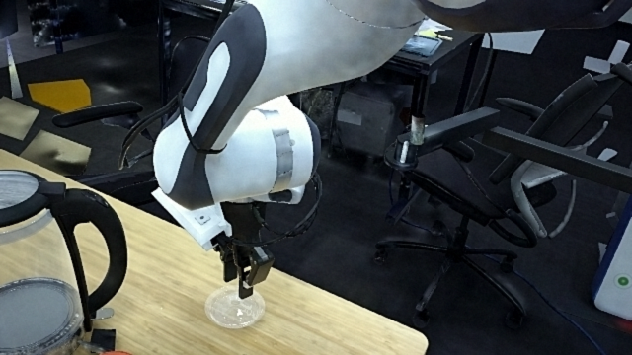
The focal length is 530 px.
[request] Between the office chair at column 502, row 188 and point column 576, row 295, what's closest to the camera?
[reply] office chair at column 502, row 188
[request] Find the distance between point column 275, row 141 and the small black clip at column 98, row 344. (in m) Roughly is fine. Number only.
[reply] 0.4
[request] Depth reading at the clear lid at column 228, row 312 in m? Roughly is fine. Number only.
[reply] 0.8
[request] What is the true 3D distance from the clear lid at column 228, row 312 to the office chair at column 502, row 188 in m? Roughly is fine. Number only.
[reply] 1.3
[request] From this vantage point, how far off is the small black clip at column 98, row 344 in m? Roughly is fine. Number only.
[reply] 0.7
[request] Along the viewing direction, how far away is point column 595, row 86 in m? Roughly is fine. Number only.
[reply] 1.3
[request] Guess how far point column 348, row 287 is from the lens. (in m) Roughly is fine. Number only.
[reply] 2.0
